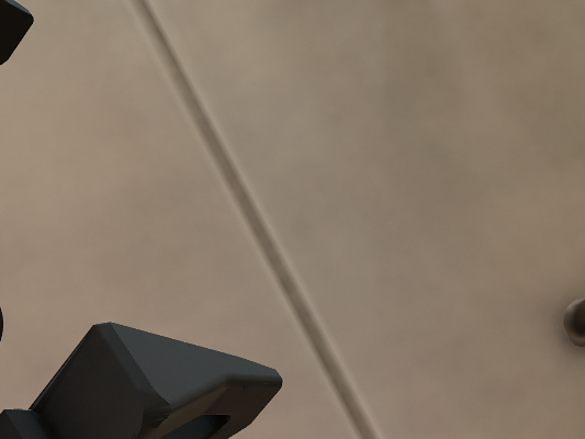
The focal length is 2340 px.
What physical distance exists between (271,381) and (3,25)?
10.4 cm

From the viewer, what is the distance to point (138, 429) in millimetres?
391

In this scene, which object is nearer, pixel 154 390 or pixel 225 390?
pixel 154 390

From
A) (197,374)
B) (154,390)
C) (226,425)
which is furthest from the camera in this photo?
(226,425)

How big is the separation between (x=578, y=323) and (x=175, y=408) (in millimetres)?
1083

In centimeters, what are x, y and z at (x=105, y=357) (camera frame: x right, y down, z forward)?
(-3.2, 2.3, 39.5)

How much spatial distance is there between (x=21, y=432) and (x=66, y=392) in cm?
1.0

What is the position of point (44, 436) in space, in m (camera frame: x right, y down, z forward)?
(-0.043, 0.037, 0.403)

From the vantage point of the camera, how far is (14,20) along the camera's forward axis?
50.4 cm

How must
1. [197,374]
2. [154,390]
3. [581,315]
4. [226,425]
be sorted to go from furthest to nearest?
[581,315] > [226,425] > [197,374] > [154,390]

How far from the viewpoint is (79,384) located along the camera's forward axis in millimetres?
400

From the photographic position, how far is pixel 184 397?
40.4cm

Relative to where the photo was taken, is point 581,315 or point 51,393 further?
point 581,315

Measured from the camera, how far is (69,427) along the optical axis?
0.402m

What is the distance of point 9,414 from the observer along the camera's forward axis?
403mm

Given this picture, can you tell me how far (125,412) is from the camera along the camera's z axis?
39.3cm

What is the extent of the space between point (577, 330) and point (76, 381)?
1087mm

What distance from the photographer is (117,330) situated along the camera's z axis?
15.73 inches

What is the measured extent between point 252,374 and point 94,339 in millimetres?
59

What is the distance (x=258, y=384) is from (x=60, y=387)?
5.9 cm

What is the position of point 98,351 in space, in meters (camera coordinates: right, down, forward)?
(-0.033, 0.022, 0.396)

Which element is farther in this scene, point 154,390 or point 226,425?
point 226,425

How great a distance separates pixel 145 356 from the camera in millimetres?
402
